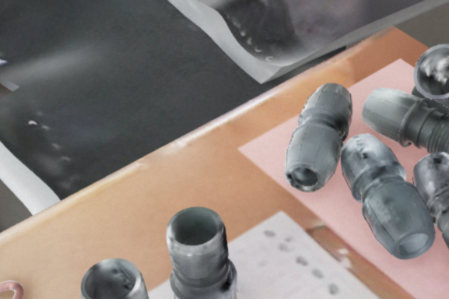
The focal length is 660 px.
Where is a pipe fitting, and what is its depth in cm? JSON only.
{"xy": [202, 240], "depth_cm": 44.6}
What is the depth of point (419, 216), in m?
0.485
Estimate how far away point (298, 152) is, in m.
0.547
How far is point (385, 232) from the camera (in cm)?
49.1
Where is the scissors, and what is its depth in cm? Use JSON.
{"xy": [18, 290], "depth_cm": 51.1}
